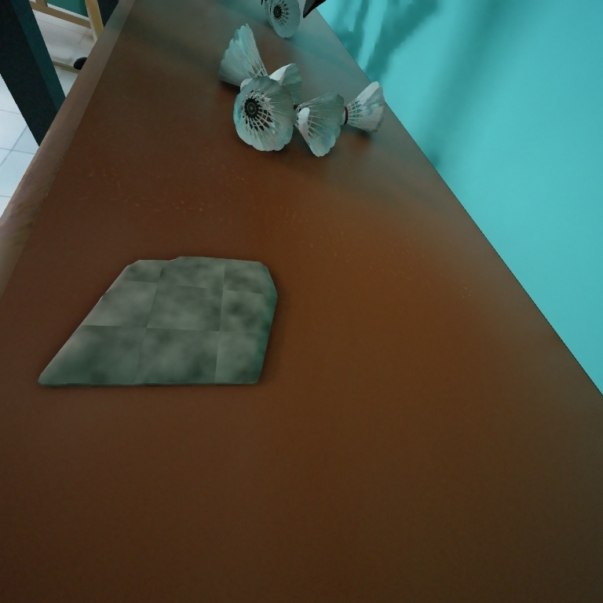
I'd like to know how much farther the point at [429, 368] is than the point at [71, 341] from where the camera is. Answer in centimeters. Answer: 7.2
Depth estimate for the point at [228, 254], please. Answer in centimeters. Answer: 18.4
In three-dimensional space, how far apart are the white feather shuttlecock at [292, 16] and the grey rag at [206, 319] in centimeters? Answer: 74.5
